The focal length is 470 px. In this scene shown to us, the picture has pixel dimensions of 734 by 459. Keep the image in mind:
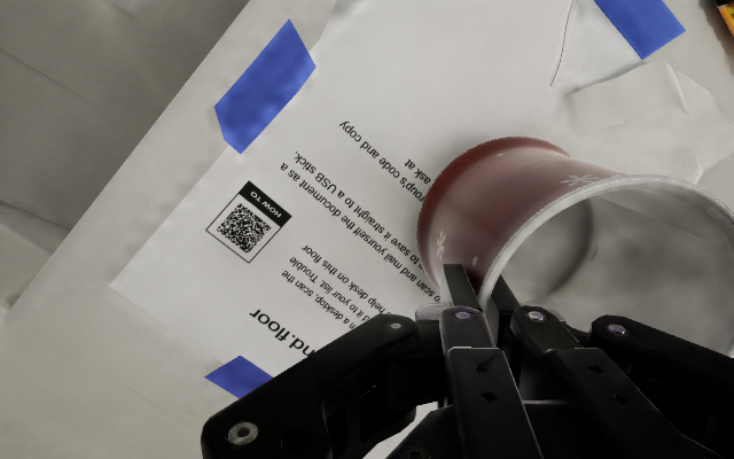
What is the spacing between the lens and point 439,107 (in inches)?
9.17

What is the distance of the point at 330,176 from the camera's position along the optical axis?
238 mm

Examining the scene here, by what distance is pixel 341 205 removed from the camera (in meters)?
0.243

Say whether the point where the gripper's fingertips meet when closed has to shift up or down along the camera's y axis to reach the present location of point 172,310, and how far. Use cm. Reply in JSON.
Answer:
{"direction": "down", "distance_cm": 2.2}

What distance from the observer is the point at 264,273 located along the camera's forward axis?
0.819 ft

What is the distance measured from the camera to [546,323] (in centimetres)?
11.9

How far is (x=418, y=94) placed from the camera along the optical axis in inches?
9.05

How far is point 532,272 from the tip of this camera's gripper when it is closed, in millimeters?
81

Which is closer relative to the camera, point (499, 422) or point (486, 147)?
point (499, 422)

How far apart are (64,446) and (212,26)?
0.869 feet

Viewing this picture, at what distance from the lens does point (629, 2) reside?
227 mm

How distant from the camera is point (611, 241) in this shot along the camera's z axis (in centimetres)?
21.1

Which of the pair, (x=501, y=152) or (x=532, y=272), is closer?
(x=501, y=152)

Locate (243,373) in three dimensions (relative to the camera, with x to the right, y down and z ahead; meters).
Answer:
(-0.070, 0.082, 0.266)

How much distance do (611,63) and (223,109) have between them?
7.64 inches

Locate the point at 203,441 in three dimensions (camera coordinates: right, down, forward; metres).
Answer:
(-0.028, 0.037, 0.081)

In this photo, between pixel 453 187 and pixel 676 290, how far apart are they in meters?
0.093

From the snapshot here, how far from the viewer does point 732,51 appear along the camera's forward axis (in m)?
0.240

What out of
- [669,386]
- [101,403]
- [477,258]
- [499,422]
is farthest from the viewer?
[101,403]

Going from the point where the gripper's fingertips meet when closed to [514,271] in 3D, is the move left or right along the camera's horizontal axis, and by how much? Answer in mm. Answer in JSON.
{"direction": "right", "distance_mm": 38}

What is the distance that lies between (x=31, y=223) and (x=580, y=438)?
349mm

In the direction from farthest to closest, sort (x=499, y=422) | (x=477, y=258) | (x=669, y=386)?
(x=477, y=258)
(x=669, y=386)
(x=499, y=422)

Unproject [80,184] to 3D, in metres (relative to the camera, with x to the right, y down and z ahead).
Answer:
(-0.190, -0.030, 0.311)

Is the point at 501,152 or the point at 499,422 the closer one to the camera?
the point at 499,422

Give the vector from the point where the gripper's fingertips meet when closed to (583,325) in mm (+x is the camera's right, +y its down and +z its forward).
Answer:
(60, 21, 38)

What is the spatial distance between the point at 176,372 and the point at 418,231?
0.158 meters

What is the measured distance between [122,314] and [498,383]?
8.82 inches
